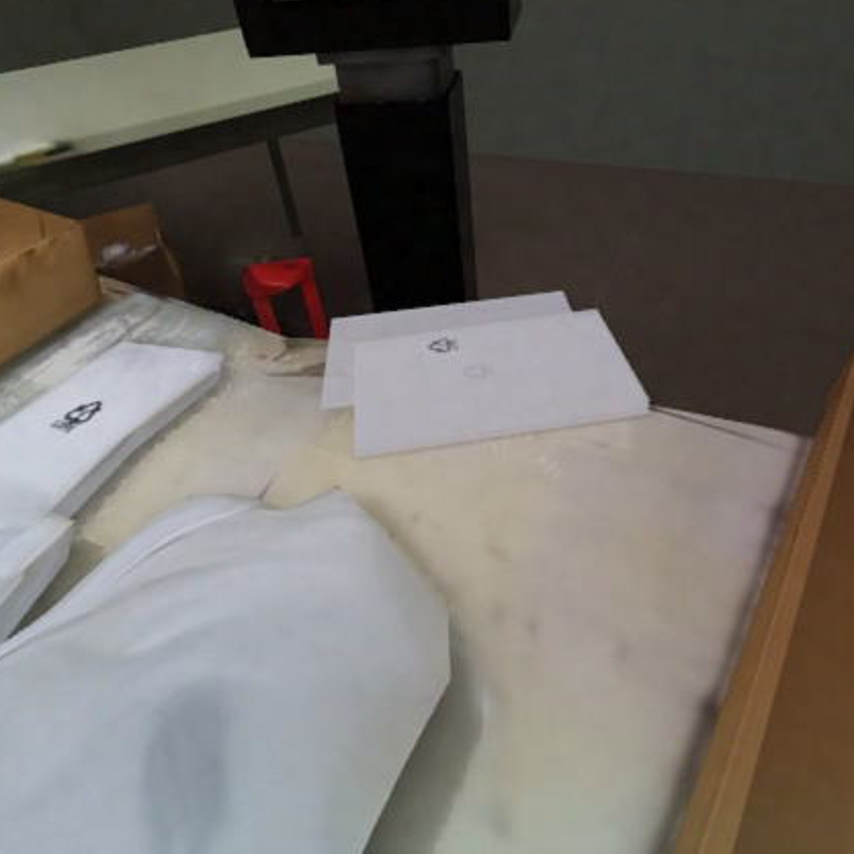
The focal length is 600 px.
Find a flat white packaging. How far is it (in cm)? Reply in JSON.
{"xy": [510, 328], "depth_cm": 44.8}
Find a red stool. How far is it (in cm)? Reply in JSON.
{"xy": [271, 279], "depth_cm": 128.6}
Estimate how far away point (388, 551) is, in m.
0.283
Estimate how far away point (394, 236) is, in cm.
79.9
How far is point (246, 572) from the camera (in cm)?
25.4
